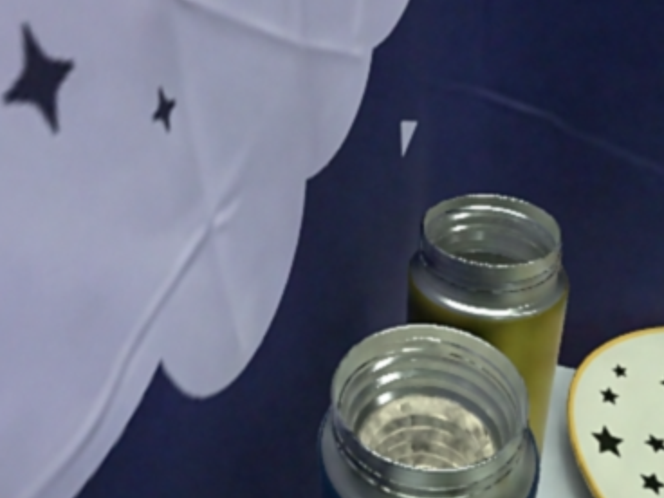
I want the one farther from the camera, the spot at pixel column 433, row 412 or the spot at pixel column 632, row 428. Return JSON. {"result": "spot at pixel column 632, row 428"}
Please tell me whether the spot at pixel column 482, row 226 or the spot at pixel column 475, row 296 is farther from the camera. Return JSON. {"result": "spot at pixel column 482, row 226"}
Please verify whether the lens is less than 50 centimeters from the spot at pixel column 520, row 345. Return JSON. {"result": true}
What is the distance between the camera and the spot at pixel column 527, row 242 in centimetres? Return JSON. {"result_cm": 27.2}
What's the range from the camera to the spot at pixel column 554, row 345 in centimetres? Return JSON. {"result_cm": 25.5}
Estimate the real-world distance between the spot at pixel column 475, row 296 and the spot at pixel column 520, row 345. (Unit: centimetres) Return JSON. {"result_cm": 2.6}
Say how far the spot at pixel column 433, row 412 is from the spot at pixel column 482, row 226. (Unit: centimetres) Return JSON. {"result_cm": 9.8}
